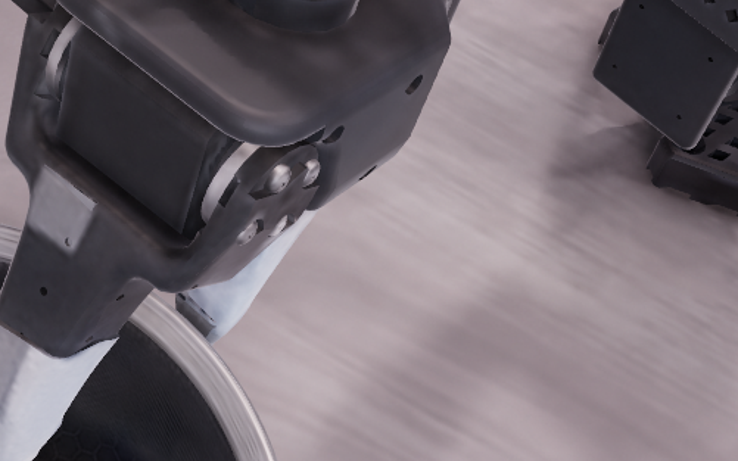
In this picture, how far from the camera is the surface at <520, 170>? [centimetres]
=> 42.0
What's the distance between the surface at <448, 402> and the surface at <33, 55>? [centimetres]
=> 19.4
Say which is more distant from the camera: the surface at <282, 270> or the surface at <33, 55>.
=> surface at <282, 270>
What's the straight distance from the surface at <302, 50> over to the surface at <438, 105>? [centimetres]
=> 23.9
Distance of the surface at <302, 50> from the lens? [centimetres]
=> 19.5
